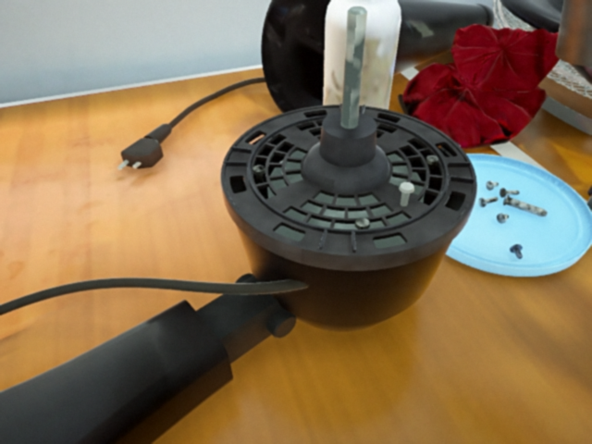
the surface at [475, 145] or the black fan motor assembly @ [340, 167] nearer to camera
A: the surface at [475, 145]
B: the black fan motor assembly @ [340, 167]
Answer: B
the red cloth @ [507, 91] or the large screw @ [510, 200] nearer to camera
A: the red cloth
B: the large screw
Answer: B
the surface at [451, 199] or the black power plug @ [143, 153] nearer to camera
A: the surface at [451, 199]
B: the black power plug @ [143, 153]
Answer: A
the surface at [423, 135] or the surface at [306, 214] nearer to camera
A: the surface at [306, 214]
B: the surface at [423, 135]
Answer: A
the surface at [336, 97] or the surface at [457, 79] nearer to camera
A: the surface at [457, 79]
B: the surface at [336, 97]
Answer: B
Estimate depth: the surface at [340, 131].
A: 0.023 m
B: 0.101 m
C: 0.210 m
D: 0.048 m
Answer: C
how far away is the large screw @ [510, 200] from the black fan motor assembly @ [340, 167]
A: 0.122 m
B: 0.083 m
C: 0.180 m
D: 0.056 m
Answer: C
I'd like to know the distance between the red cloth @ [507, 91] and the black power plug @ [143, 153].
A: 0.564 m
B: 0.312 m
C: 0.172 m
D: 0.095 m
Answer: B
